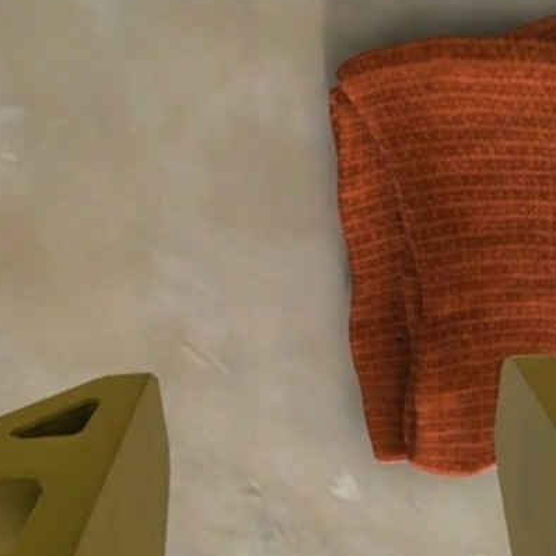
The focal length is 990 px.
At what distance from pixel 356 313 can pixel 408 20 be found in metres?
0.056

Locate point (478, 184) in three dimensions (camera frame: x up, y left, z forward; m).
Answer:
(0.016, -0.035, 0.169)

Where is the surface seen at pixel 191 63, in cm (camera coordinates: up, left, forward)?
(3.8, 1.5, 17.3)

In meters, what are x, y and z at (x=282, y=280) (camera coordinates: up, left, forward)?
(-0.001, -0.001, 0.192)

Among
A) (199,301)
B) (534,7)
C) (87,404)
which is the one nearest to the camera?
(87,404)

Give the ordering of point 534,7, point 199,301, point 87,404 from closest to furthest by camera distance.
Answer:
point 87,404
point 534,7
point 199,301

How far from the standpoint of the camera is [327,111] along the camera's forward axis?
17.7 cm

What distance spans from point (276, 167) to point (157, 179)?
0.072 feet

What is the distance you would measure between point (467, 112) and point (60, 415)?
0.334 feet

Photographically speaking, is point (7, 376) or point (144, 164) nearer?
point (144, 164)

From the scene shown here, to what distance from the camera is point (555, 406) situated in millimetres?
79

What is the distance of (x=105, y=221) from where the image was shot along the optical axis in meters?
0.186

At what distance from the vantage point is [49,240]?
0.617 ft

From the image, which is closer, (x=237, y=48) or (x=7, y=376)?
(x=237, y=48)

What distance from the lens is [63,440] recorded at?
0.078 m

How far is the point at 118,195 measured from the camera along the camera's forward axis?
0.184 m

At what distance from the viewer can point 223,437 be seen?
20.8 cm

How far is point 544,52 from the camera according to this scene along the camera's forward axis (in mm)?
156

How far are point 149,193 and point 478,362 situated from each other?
0.068m

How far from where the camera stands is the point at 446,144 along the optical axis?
6.54 inches

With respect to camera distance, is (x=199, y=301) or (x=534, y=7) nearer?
(x=534, y=7)

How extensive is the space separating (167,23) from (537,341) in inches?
3.46

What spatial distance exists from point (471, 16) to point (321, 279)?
0.187 feet
